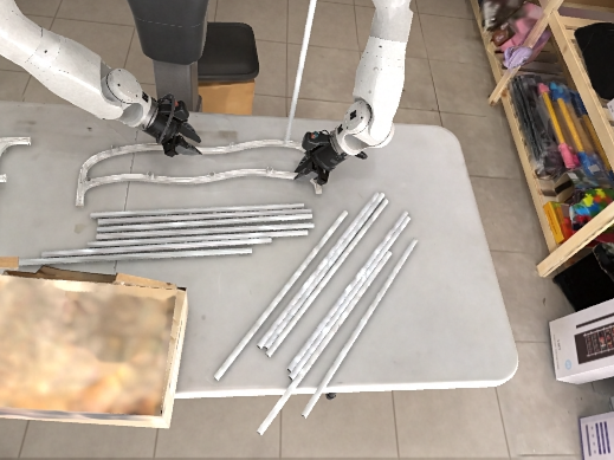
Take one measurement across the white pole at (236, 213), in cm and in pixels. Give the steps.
Actual span ≈ 49.3 cm
Edge pixels: (98, 221), (312, 210)
Apparent span = √((312 - 98)² + (221 - 210)²) = 214 px
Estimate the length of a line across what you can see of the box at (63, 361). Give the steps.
Actual span ≈ 25.7 cm
Edge pixels: (60, 420), (69, 271)
Apparent span = √((69 - 60)² + (420 - 271)²) = 149 px
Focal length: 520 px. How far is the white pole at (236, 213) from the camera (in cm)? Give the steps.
Depth = focal length × actual span / apparent span = 520 × 49.3 / 214 = 119.8 cm
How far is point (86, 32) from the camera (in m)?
2.484
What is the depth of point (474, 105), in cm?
261.4
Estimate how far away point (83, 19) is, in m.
2.529
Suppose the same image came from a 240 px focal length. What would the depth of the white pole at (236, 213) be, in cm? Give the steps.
Depth = focal length × actual span / apparent span = 240 × 49.3 / 214 = 55.3 cm
